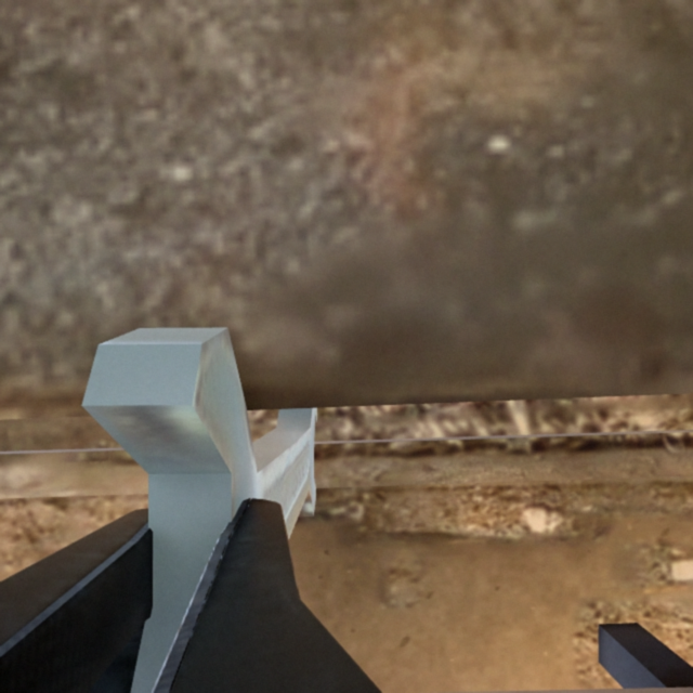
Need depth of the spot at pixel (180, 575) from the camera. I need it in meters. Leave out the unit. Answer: 0.087
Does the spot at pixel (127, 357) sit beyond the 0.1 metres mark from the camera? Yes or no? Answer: No.
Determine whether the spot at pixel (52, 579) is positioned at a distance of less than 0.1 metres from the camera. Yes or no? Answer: Yes.
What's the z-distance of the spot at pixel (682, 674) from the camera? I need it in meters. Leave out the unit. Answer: 0.705
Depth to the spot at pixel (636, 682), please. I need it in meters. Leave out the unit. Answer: 0.747
